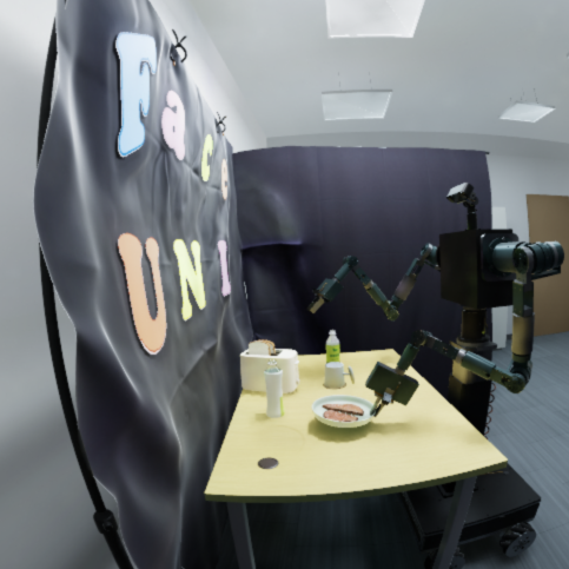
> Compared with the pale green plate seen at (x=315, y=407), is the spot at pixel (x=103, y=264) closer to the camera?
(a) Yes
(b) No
a
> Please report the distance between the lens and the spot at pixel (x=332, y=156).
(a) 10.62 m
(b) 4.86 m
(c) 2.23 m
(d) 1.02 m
c
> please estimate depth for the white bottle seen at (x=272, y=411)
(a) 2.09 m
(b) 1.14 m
b
